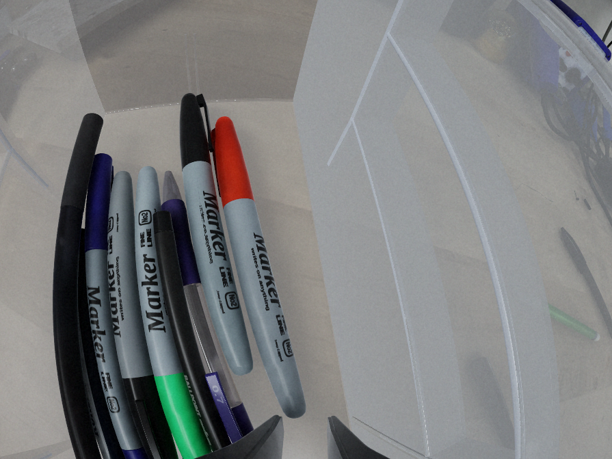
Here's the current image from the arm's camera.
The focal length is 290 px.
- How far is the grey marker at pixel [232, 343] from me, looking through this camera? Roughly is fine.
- 0.09 m
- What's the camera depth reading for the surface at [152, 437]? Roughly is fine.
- 0.07 m
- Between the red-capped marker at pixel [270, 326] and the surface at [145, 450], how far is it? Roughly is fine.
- 0.07 m
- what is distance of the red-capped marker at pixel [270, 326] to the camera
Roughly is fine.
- 0.10 m
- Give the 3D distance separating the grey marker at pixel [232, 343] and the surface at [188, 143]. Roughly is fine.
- 0.09 m
